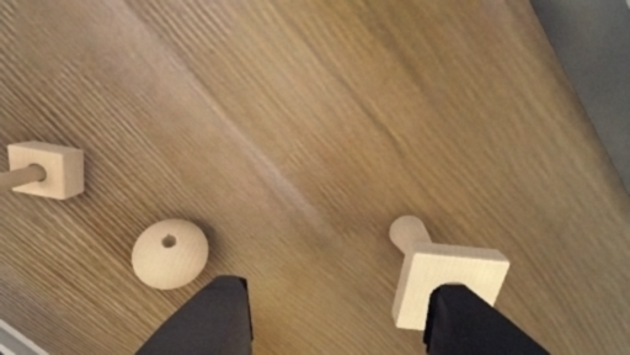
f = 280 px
- What two moves in the plane perpendicular to the gripper's axis would put the TCP in line with the thin wooden peg at (31, 173) in inches? Format: JSON Count right and down as positive.
- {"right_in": -6.4, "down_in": -0.7}
- how much sideways and how much vertical for the gripper to target the spot at (366, 326)
Answer in inches. Format: JSON Use signs: + is right and down.
- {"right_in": 1.3, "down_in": 4.4}
- The wooden ball at (165, 240): left or right of the hand? Format: JSON
- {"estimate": "left"}
- In the left-right direction, how far is the spot at (383, 11) from the fingers in inches? Format: JSON Positive means right.
- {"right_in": 1.2}
- Compute the distance along the gripper's forward axis from the finger tips to the wooden ball at (165, 240). Answer in inches. Format: JSON
- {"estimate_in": 3.0}
- Which way and how far, horizontally and vertically, to line the fingers up with the spot at (65, 318) in inches? Format: JSON Use signs: + is right and down.
- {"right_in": -7.5, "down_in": 4.0}
- Along the approach direction, how far must the gripper still advance to reach the thin wooden peg at (31, 173) in inches? Format: JSON
- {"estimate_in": 3.3}
- The spot at (65, 318): still ahead of the fingertips after they advance 2 in in the direction they face? Format: JSON
- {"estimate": true}
